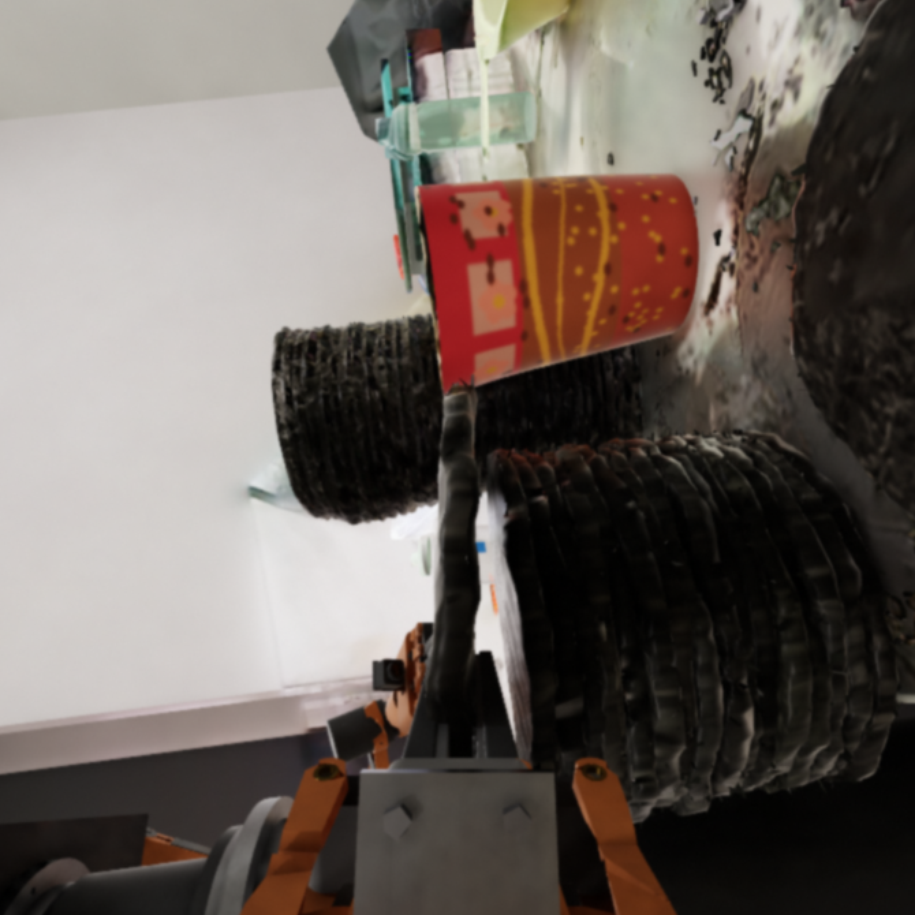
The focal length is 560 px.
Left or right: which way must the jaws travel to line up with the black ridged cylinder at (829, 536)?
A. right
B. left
A. right

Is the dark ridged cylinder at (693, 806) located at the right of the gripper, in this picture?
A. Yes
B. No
A. Yes

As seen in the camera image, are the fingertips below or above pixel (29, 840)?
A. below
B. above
B. above

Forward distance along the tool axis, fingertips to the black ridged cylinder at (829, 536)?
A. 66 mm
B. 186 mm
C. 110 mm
A. 66 mm

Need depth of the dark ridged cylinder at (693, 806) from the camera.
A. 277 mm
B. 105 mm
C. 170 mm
A. 277 mm

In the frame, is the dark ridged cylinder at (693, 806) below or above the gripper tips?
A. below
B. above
A. below

